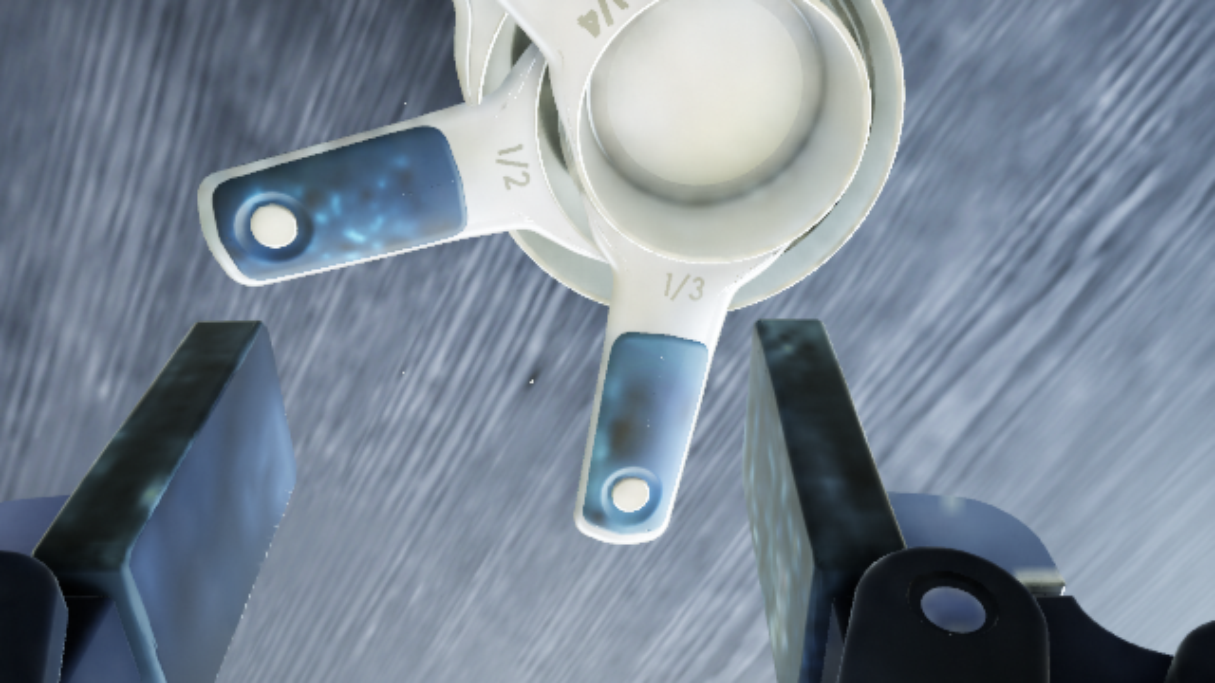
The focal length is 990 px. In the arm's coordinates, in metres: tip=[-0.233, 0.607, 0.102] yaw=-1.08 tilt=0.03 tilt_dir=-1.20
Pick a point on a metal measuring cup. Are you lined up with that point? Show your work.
Metal measuring cup: pixel (509, 156)
Going straight down, the gripper lands at: (543, 67)
Gap right in the image ≈ -0.006 m
Gap up in the image ≈ -0.009 m
Image right, in the arm's axes = (cos(yaw), sin(yaw)) = (cos(-1.08), sin(-1.08)) = (0.471, -0.882)
Image up, in the arm's axes = (-sin(yaw), cos(yaw)) = (0.882, 0.471)
Move = gap right × image right + gap up × image up = -0.006 × (0.471, -0.882) + (-0.009) × (0.882, 0.471) = (-0.011, 0.001) m
Target = tip + move = (-0.233, 0.607) + (-0.011, 0.001) = (-0.244, 0.608) m
Distance to move = √((-0.011)² + 0.001²) = 0.011 m
Lined up (within 0.02 m)? 0.011 < 0.02, so yes
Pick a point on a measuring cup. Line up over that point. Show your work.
Measuring cup: pixel (635, 494)
Going straight down, the gripper lands at: (543, 67)
Gap right in the image ≈ 0.019 m
Gap up in the image ≈ -0.087 m
Image right, in the arm's axes = (cos(yaw), sin(yaw)) = (cos(-1.08), sin(-1.08)) = (0.471, -0.882)
Image up, in the arm's axes = (-sin(yaw), cos(yaw)) = (0.882, 0.471)
Move = gap right × image right + gap up × image up = 0.019 × (0.471, -0.882) + (-0.087) × (0.882, 0.471) = (-0.068, -0.058) m
Target = tip + move = (-0.233, 0.607) + (-0.068, -0.058) = (-0.301, 0.549) m
Distance to move = √((-0.068)² + (-0.058)²) = 0.089 m
Lined up before the move (within 0.02 m)? 0.089 ≥ 0.02, so no
